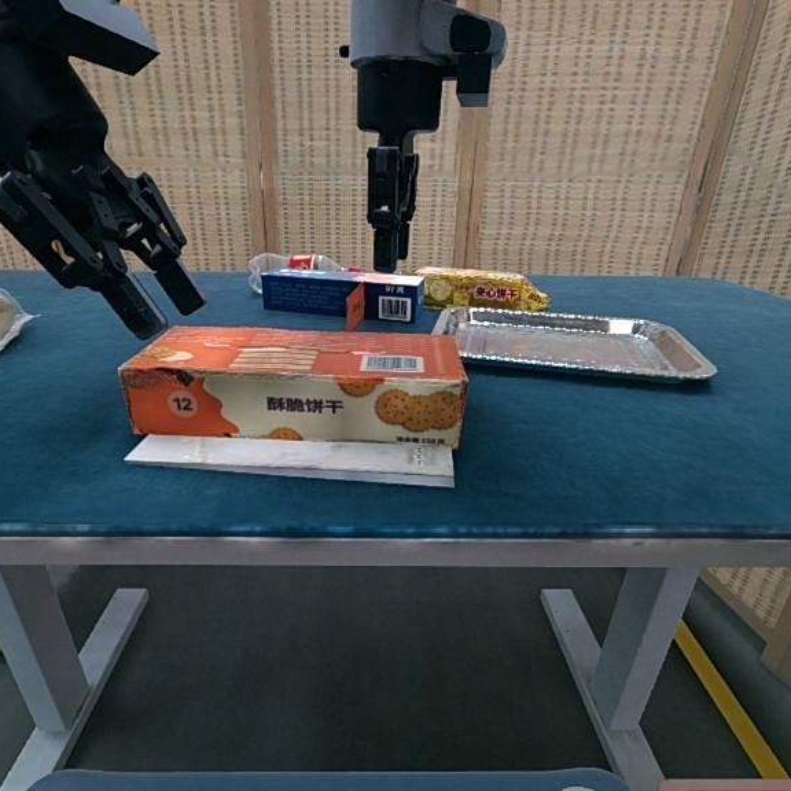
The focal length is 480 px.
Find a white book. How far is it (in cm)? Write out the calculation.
Pixel: (271, 459)
Endpoints: (138, 446), (453, 467)
Size in the image = sqrt((453 - 138)^2 + (467 - 446)^2) = 316 px
Physical size ≈ 20.5 cm
Distance from the camera = focal length * physical size / size in the image = 480 * 20.5 / 316 = 31.1 cm
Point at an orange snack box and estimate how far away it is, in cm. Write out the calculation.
Pixel: (330, 370)
Endpoints: (119, 376), (466, 392)
Size in the image = sqrt((466 - 119)^2 + (392 - 376)^2) = 347 px
Physical size ≈ 22.4 cm
Distance from the camera = focal length * physical size / size in the image = 480 * 22.4 / 347 = 31.0 cm
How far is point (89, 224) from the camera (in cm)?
29.2
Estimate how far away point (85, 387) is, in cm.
41.0
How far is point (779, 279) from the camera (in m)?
0.917
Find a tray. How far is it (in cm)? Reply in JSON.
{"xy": [622, 348], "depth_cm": 51.5}
